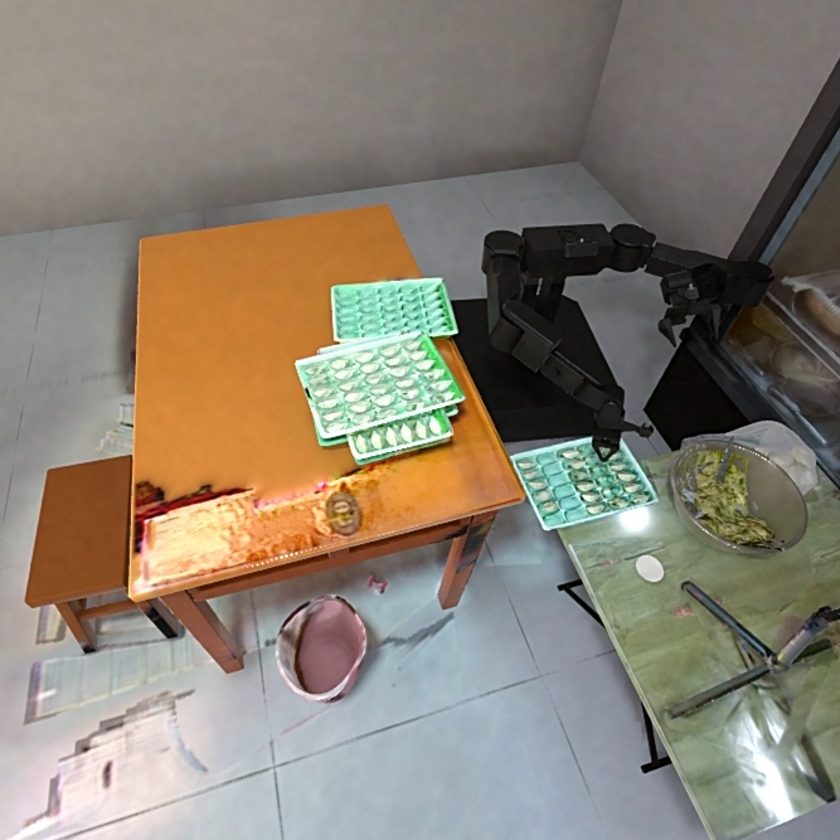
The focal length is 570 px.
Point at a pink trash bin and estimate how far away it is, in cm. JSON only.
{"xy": [329, 641], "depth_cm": 174.4}
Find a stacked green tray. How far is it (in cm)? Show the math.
Location: (384, 364)
Endpoints: (308, 400), (445, 362)
Apparent size = sqrt((445 - 308)**2 + (400 - 362)**2) = 142 px
Physical size ~ 33.2 cm
Depth = focal length * physical size / apparent size = 570 * 33.2 / 142 = 133.3 cm
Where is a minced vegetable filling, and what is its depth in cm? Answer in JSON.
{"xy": [722, 516], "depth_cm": 148.0}
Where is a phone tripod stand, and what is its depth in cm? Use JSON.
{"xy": [814, 627], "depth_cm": 104.6}
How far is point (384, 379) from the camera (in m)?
1.35
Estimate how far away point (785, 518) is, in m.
1.43
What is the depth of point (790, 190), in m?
1.55
